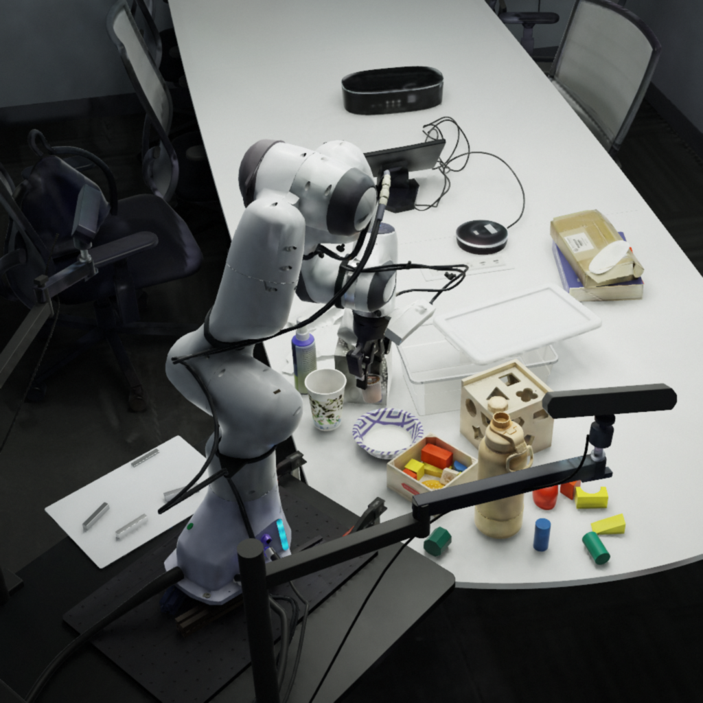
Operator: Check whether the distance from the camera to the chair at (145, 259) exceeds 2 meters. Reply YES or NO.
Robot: YES
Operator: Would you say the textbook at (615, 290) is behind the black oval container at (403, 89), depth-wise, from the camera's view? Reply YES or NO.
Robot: NO
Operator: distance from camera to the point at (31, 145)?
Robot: The depth is 3.29 meters.
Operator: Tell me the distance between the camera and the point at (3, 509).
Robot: 3.32 meters or so.
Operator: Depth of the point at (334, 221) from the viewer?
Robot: 1.70 meters from the camera.
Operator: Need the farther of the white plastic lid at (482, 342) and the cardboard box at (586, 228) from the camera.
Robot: The cardboard box, by depth.
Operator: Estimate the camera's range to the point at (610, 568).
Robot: 2.17 meters or so.
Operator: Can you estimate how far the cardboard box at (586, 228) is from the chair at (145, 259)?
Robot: About 1.35 meters, straight-line.
